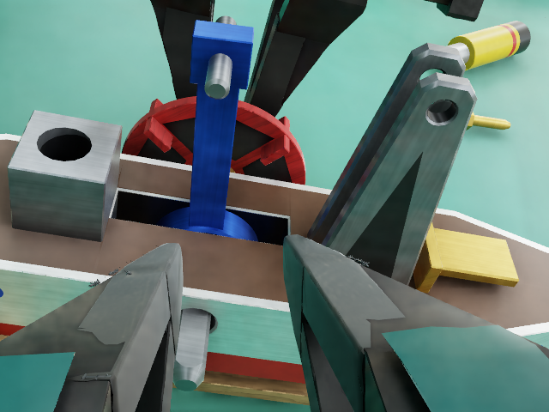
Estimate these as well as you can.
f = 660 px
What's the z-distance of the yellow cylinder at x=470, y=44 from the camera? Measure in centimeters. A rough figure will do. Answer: 41 cm.
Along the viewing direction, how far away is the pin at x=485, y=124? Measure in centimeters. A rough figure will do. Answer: 37 cm.
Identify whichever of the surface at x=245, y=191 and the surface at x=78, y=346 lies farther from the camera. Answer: The surface at x=245, y=191.
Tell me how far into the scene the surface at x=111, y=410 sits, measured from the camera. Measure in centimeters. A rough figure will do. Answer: 8 cm.
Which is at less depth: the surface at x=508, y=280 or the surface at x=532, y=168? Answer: The surface at x=508, y=280.
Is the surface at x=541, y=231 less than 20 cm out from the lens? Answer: No.
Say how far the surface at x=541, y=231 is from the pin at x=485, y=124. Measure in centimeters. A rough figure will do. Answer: 8 cm.
